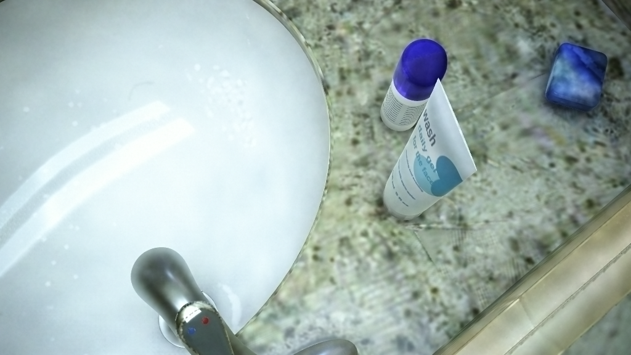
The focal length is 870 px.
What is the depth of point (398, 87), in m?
0.626
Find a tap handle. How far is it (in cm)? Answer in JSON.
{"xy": [203, 336], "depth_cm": 52.1}
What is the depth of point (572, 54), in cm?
71.9
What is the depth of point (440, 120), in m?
0.530
